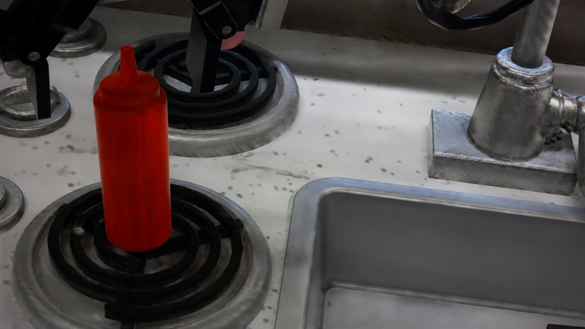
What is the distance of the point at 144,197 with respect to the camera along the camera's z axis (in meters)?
0.489

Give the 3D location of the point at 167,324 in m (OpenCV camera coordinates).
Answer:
(-0.061, 0.079, 0.491)

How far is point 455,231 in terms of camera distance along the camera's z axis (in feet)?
1.972

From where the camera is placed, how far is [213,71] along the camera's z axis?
45.9 centimetres

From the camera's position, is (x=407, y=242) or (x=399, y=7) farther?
(x=399, y=7)

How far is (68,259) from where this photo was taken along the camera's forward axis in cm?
52.0

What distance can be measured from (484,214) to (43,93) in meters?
0.282

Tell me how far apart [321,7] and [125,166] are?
0.297 meters

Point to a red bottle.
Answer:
[140,211]

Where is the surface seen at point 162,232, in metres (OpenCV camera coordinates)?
(-0.066, 0.034, 0.507)

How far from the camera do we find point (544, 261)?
23.88 inches

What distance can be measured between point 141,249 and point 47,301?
5.3 cm

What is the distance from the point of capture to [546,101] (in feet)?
1.931

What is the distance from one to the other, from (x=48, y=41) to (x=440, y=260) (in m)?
0.302

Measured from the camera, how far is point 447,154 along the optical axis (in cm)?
60.5

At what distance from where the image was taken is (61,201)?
1.794 feet

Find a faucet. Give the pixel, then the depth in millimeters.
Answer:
(533,56), 576 millimeters

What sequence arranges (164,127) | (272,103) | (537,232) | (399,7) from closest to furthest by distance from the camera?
(164,127)
(537,232)
(272,103)
(399,7)
